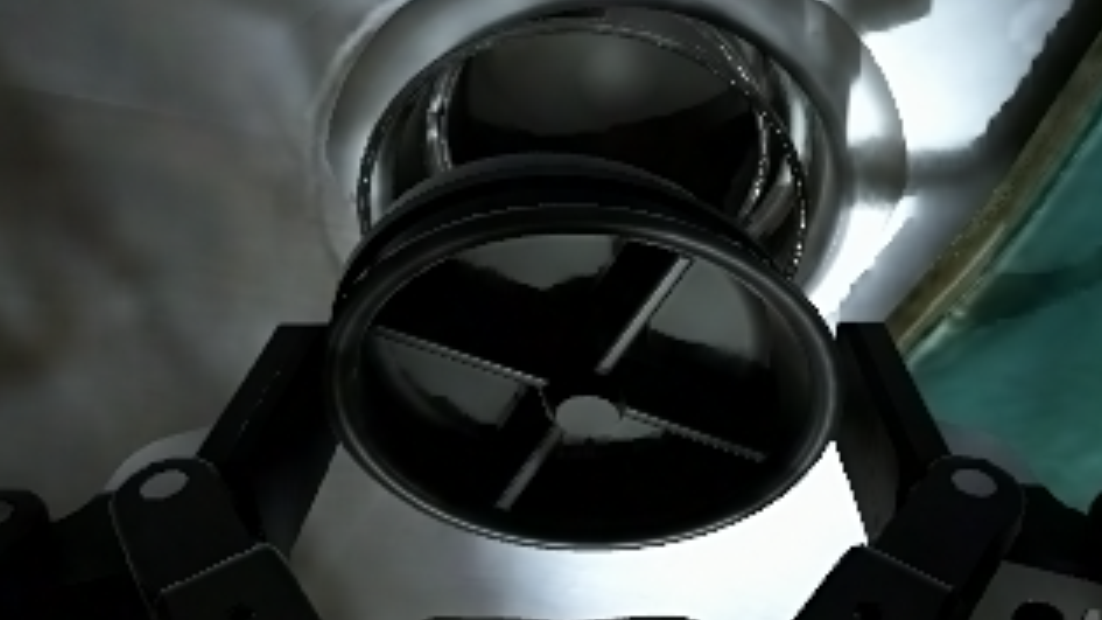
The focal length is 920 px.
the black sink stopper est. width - 8cm
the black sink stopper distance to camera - 14cm
